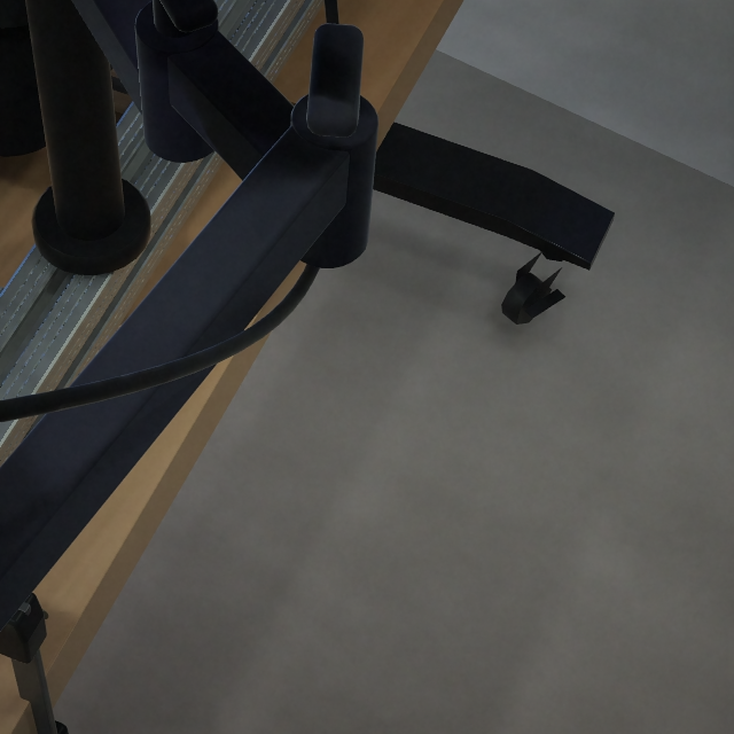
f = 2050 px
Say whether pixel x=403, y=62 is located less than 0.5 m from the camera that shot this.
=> no
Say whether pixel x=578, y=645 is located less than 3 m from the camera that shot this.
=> yes
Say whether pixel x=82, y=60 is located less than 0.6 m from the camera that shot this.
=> no
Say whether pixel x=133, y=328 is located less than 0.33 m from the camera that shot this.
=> no
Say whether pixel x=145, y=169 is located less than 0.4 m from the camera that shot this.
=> no
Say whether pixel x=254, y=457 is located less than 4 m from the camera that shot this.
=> yes
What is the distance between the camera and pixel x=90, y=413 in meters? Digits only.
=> 0.515
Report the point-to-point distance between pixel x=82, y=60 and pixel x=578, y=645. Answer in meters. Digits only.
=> 1.132
